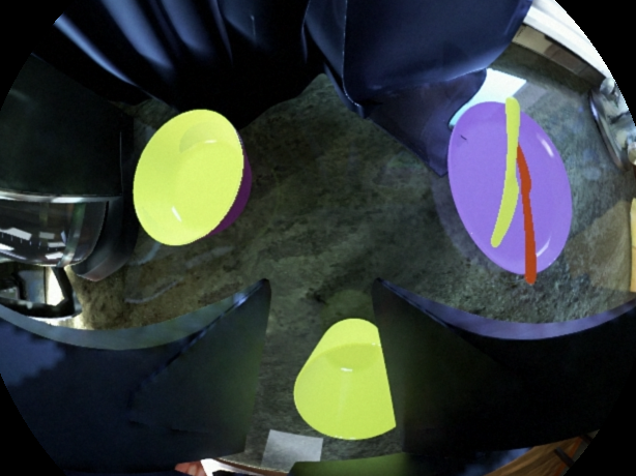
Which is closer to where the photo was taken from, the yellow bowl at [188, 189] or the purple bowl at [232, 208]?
the purple bowl
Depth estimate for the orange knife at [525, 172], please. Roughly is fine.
18 cm
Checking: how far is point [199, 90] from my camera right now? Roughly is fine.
22 cm
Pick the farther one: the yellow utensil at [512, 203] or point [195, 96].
point [195, 96]
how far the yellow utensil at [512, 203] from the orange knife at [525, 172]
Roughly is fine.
5 cm
